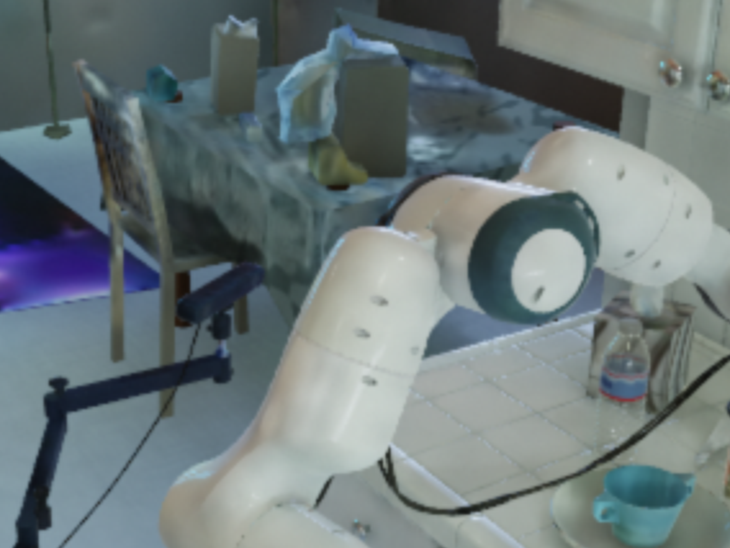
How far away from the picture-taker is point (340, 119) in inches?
128.57

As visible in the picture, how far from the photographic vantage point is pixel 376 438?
1107 millimetres

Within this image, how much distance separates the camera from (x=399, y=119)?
325.3 centimetres

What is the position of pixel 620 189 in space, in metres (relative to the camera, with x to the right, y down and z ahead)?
(0.215, -0.071, 1.161)

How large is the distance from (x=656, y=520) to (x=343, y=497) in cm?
50.7

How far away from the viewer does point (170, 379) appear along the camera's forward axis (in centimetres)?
179.4

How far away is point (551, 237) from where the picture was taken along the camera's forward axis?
3.525 feet

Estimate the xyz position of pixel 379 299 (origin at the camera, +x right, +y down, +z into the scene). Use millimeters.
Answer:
(11, 21, 1090)

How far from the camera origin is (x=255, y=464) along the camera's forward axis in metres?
1.12

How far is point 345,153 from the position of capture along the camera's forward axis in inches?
128.64

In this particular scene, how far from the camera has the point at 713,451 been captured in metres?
1.84

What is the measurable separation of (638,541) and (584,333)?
598mm

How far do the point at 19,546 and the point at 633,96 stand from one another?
1.20 metres

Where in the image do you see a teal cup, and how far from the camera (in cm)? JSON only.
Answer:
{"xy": [631, 515], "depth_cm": 159.6}

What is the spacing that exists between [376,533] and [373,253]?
0.87 m
